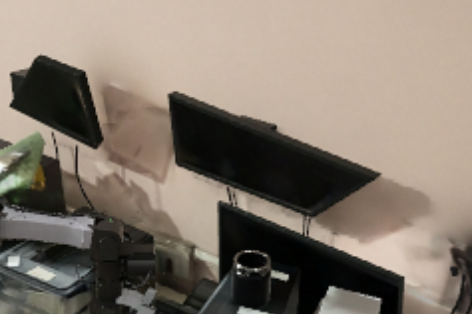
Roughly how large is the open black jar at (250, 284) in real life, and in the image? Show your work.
True span ≈ 11.3 cm
Endpoints: (250, 250), (250, 307)
Span in pixels = 307 − 250 = 57 px
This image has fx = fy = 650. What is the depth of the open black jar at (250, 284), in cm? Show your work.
Depth = focal length × true span / span in pixels = 650 × 11.3 / 57 = 128.9 cm
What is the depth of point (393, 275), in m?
1.38
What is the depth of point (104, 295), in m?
1.44
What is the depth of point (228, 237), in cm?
161.4
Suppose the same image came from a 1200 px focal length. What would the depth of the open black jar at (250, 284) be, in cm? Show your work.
Depth = focal length × true span / span in pixels = 1200 × 11.3 / 57 = 237.9 cm
